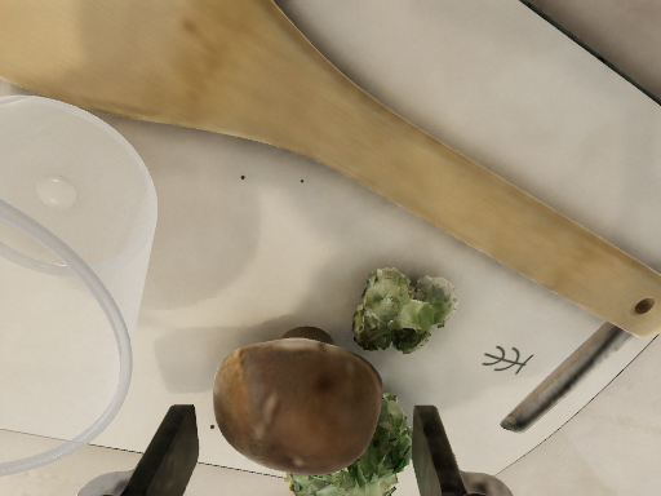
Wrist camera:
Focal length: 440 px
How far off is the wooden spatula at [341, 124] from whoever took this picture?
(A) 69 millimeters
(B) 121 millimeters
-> B
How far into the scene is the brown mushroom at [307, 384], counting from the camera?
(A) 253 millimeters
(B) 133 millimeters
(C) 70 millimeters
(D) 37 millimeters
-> B
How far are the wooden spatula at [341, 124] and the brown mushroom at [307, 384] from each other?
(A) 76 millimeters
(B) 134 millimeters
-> A
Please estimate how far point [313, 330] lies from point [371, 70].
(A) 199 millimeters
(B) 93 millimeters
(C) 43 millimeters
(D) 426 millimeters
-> B
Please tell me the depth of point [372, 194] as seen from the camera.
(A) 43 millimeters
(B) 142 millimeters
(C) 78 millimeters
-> B
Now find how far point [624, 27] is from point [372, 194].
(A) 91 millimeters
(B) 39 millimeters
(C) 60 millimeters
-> A
